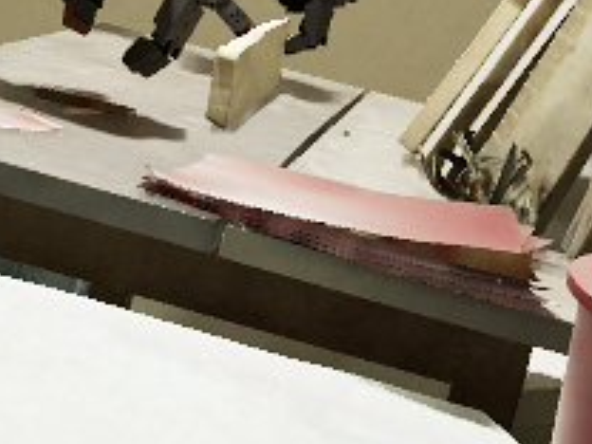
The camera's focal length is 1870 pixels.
the pale wooden strip near (240,92) or the sandpaper sheet near (462,229) farther away: The pale wooden strip
direct distance the spot at pixel (197,126)–the pale wooden strip near (240,92): 0.09 m
closer: the spot at pixel (197,214) or the spot at pixel (590,72): The spot at pixel (197,214)
the spot at pixel (385,300) distance to camera: 1.32 m
lens-to-spot at pixel (197,126) distance: 1.75 m
straight-line distance the spot at pixel (24,294) to the sandpaper sheet near (462,229): 0.36 m
distance camera to the spot at pixel (24,294): 1.28 m
the spot at pixel (69,38) depth: 2.18 m
